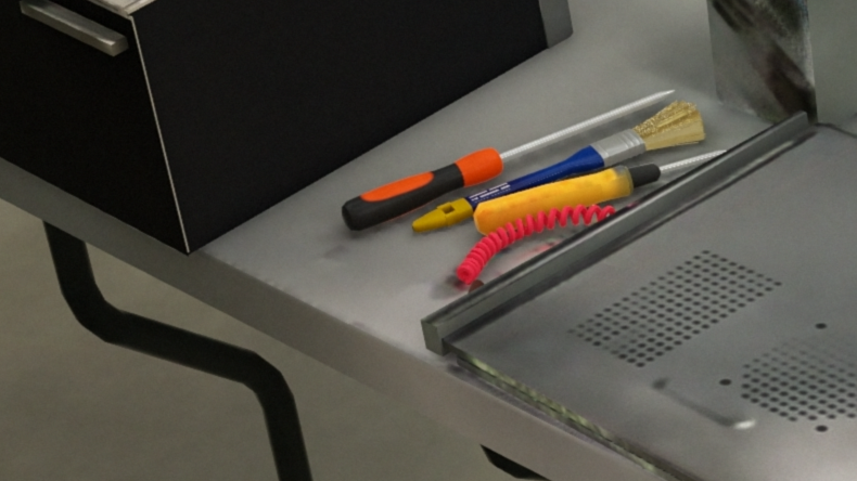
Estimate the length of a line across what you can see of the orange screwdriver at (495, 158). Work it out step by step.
Real size ≈ 23.7 cm
Edges: (342, 220), (670, 89)
Apparent size = √((670 - 342)² + (220 - 89)²) = 353 px
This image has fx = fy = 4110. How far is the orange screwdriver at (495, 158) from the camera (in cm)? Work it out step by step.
Depth = focal length × real size / apparent size = 4110 × 23.7 / 353 = 275.9 cm
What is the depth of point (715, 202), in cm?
250.6
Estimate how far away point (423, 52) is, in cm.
266.6
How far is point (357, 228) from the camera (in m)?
2.572
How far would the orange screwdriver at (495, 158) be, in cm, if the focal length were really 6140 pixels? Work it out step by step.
Depth = focal length × real size / apparent size = 6140 × 23.7 / 353 = 412.2 cm
